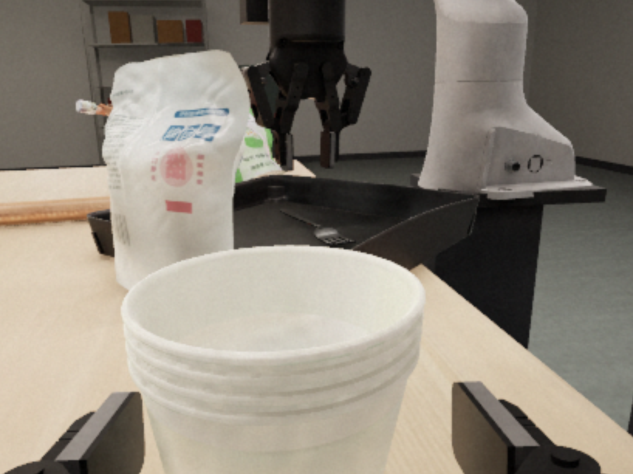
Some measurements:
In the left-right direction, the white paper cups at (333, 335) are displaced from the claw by 1.2cm to the right.
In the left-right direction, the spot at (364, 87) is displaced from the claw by 7.2cm to the right.
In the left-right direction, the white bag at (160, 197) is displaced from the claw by 8.6cm to the left.
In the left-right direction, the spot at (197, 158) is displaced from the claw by 6.0cm to the left.
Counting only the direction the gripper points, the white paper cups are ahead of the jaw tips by 2.3cm.
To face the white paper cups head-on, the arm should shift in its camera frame up.
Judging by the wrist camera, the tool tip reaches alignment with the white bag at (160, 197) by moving up.
